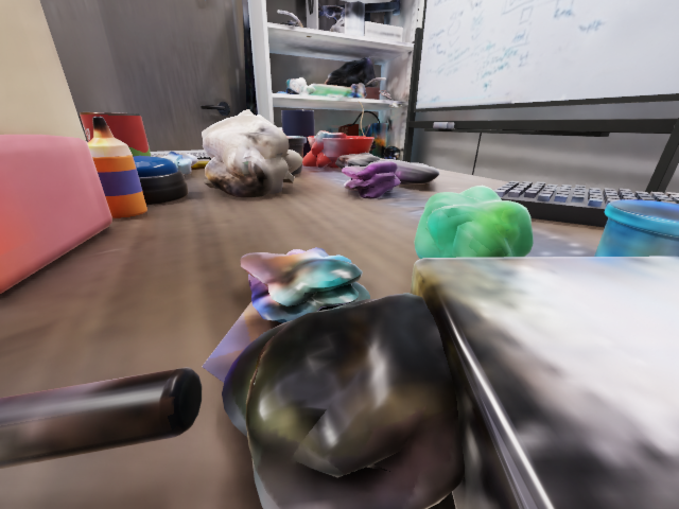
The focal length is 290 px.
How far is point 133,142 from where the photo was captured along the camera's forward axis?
0.401 m

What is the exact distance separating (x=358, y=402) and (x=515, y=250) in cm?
13.5

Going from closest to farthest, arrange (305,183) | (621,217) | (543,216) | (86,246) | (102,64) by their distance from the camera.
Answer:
1. (621,217)
2. (86,246)
3. (543,216)
4. (305,183)
5. (102,64)

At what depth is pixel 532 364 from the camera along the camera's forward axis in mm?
73

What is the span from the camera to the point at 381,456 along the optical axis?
6.1 centimetres

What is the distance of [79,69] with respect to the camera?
4.776ft

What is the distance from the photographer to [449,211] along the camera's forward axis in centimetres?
15.2

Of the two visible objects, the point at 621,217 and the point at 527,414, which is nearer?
the point at 527,414

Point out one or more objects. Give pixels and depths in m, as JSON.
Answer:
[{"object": "cream bag", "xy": [255, 157], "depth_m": 0.358}, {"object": "dark cylindrical rod", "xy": [137, 398], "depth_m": 0.062}]

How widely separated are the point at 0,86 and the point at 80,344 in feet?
0.556

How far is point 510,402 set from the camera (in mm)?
63

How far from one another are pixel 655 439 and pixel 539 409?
0.020 meters

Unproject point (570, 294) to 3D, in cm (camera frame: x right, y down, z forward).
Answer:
(8.4, 1.4, 10.4)

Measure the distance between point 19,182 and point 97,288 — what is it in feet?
0.261

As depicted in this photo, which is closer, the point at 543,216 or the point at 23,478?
the point at 23,478

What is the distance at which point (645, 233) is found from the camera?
0.539ft

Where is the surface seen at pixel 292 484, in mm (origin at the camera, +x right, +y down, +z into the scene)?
(-10, 49, 61)

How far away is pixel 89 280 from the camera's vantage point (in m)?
0.178
